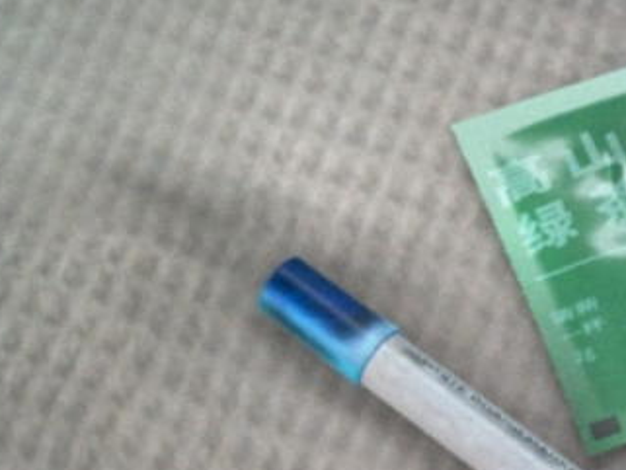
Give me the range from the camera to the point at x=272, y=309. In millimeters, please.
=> Maybe 691 mm.
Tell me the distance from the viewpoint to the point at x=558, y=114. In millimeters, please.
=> Looks like 720 mm.
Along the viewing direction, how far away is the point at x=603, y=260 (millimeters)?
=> About 698 mm from the camera.
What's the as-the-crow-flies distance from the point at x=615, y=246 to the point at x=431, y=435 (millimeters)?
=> Close to 67 mm.
